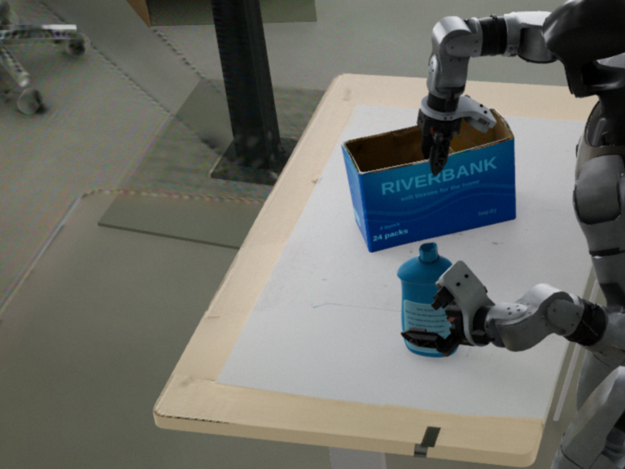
(1) Tell me the distance between the camera and the point at (601, 389). (Unit: feet)
Solution: ~10.8 feet
(2) distance camera the point at (577, 15)
(Unit: feet)
Solution: ~9.9 feet
(3) Estimate, in the real 3D scene, the distance from the point at (601, 389) to the point at (470, 212). (Unit: feet)
Solution: ~1.4 feet
(4) what is distance of the point at (596, 239) to the camera
(Unit: feet)
Solution: ~9.9 feet
